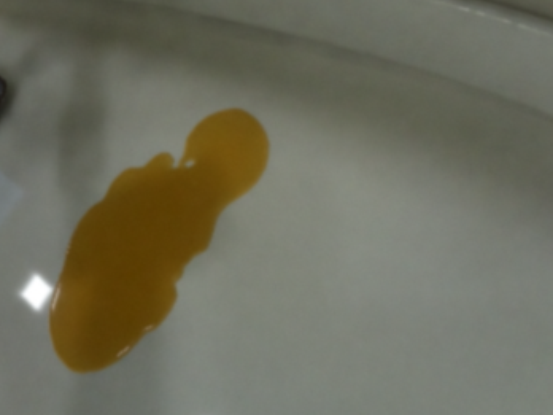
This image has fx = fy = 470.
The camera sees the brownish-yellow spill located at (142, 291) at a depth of 41 cm.
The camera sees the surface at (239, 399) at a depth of 35 cm.
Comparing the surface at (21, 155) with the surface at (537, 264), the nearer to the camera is the surface at (537, 264).
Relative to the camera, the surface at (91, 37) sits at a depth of 64 cm.
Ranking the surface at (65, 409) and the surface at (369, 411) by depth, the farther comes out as the surface at (65, 409).
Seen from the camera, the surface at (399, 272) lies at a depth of 37 cm.
